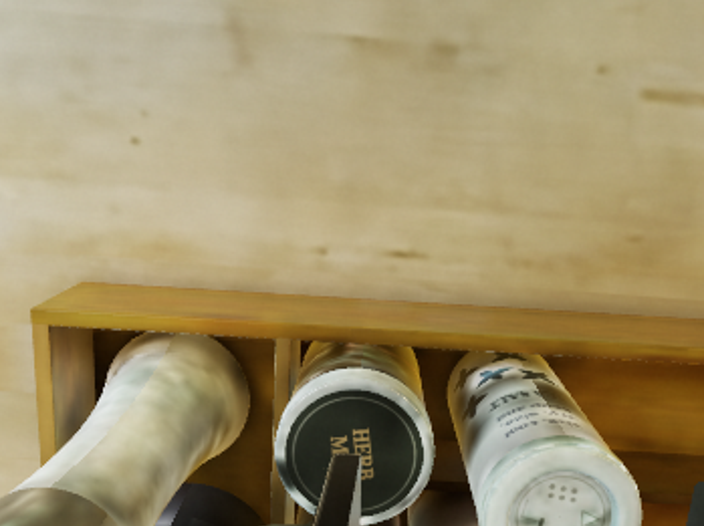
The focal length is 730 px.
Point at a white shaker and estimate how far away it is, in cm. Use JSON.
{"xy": [521, 410], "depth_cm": 24.9}
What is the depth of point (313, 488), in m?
0.248
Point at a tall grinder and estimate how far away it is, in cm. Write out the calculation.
Location: (176, 428)
Opposite edges: (98, 403), (189, 473)
Span in the image = √((189 − 98)² + (473 − 403)²) = 115 px
Actual span ≈ 4.3 cm
Depth = focal length × actual span / span in the image = 730 × 4.3 / 115 = 27.3 cm
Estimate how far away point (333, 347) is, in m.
0.282
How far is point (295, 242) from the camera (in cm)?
32.0
